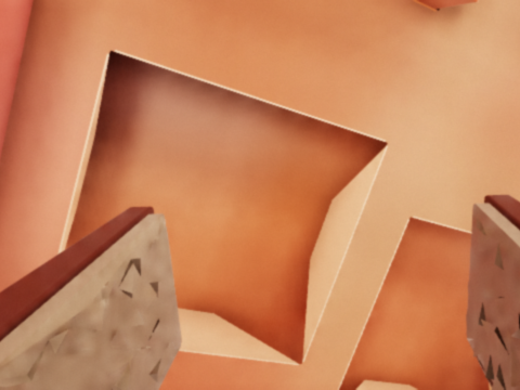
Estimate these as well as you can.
In the direction the gripper is pointing, how far off is the spot at pixel column 209, row 131?
approximately 96 millimetres

by how far is the spot at pixel column 23, row 163 above or below the gripper axis in the wrist cam image
6 millimetres up

Shift the hand to face the spot at pixel column 209, row 131: how much over and up or down?
40 millimetres to the left, then 8 millimetres up

left/right distance from the fingertips to the spot at pixel column 15, row 191
82 millimetres to the left

